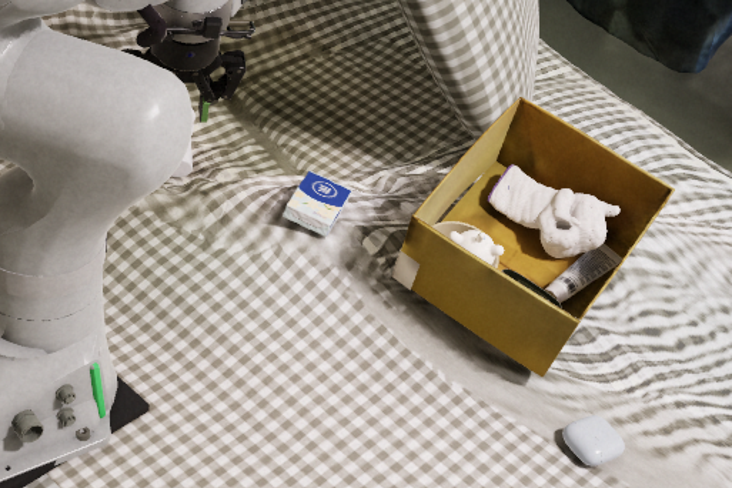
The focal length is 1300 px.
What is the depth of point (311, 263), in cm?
135.3
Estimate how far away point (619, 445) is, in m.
1.24
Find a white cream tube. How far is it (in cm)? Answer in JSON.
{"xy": [605, 261], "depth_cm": 137.9}
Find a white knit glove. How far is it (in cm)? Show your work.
Pixel: (565, 217)
Endpoints: (490, 192), (604, 239)
Apparent size = √((604 − 490)² + (239 − 192)²) = 123 px
True size ≈ 13.1 cm
Distance = focal length × true size / apparent size = 1300 × 13.1 / 123 = 138.5 cm
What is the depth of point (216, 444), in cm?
121.9
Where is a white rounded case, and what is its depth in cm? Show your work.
Pixel: (597, 447)
Endpoints: (573, 420), (611, 459)
Apparent size = √((611 − 573)² + (459 − 420)²) = 54 px
True size ≈ 5.0 cm
Distance = focal length × true size / apparent size = 1300 × 5.0 / 54 = 120.4 cm
